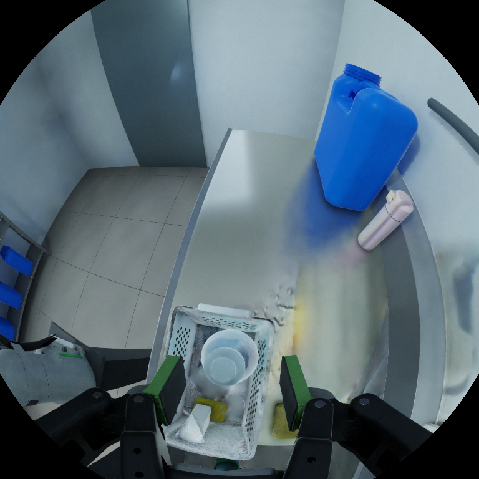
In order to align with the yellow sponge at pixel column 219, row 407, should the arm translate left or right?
left
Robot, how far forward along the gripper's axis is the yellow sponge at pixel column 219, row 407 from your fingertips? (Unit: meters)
0.179
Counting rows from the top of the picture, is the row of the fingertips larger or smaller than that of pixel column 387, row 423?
Smaller.
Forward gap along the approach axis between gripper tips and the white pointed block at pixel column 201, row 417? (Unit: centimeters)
13.1
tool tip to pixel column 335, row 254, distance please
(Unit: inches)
17.6
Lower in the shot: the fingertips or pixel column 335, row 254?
The fingertips.
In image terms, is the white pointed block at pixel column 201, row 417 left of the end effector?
Yes.
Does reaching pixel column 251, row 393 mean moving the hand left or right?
right
